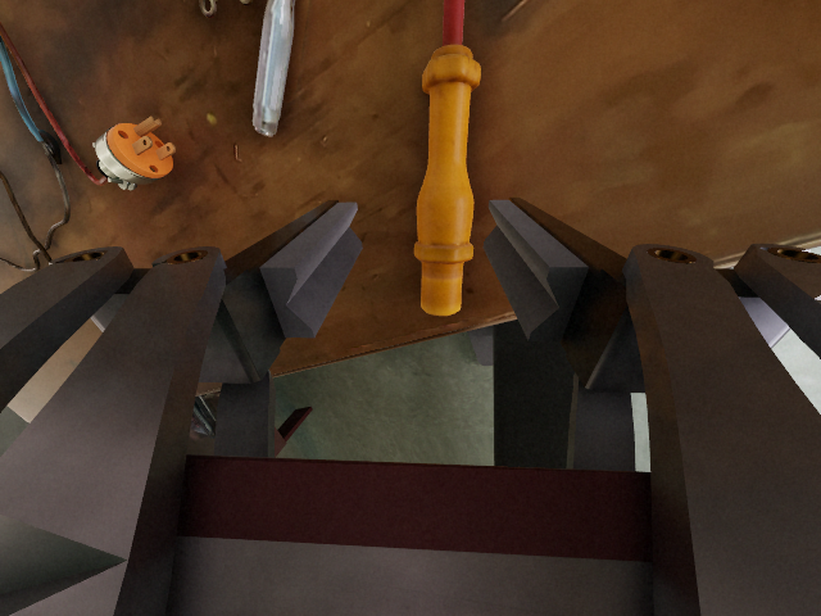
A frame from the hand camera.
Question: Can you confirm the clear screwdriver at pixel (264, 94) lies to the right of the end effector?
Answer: No.

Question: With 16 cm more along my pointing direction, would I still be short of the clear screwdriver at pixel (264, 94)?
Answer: No.

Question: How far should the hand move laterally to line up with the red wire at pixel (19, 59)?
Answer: For the red wire at pixel (19, 59): 28.1 cm left.

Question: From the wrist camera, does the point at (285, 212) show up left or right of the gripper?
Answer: It's left for the point at (285, 212).

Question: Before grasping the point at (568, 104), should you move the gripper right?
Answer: Yes.

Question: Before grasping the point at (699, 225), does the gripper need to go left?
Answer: No.

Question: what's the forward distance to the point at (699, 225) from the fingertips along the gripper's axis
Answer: 1.8 cm.

